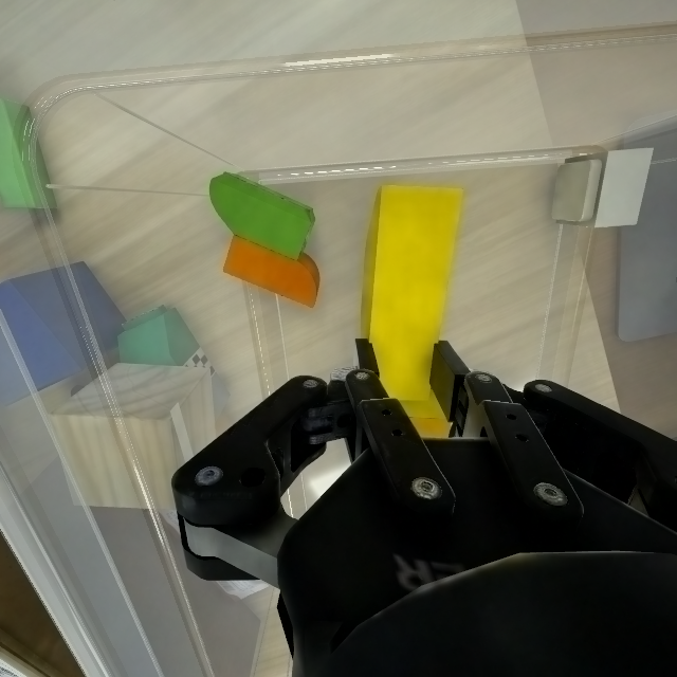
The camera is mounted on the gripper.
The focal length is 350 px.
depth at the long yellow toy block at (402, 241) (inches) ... 5.6
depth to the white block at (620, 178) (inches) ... 6.1
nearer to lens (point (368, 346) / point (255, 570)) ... point (255, 570)
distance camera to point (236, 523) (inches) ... 3.0
